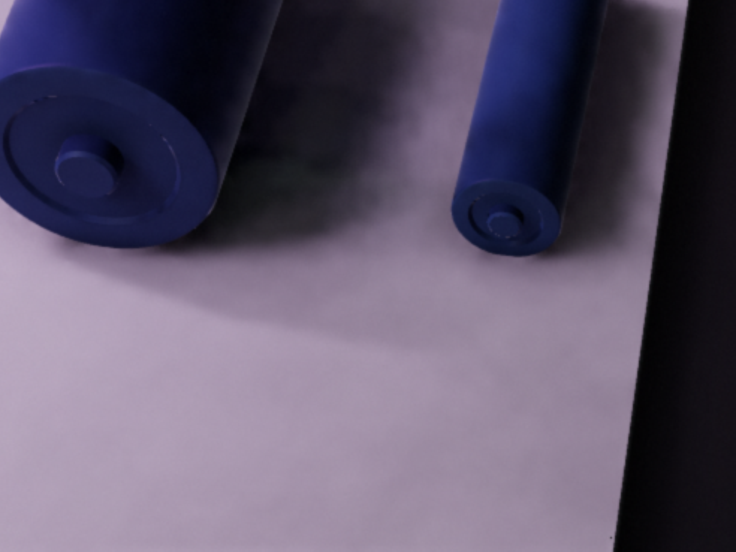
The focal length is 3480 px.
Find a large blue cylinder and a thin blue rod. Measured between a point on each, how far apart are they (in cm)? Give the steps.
Large blue cylinder: pixel (129, 3), depth ≈ 42.7 cm
Thin blue rod: pixel (549, 111), depth ≈ 43.7 cm
Gap across the image ≈ 5.4 cm
Depth gap = 43.7 − 42.7 = 1.0 cm
Straight-line distance = √(gap across the image² + depth gap²) = √(5.4² + 1.0²) = 5.5 cm
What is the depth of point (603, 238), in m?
0.439
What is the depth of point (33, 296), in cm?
43.8
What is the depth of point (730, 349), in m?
0.434
